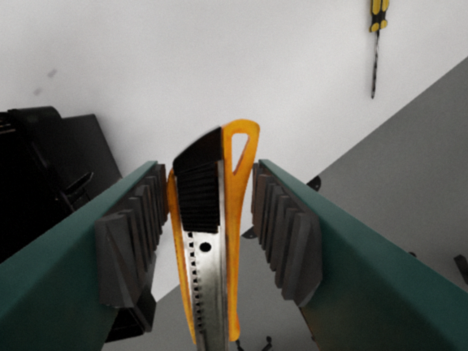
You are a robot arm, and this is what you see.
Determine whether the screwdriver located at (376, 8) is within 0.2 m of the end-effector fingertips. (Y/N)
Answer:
N
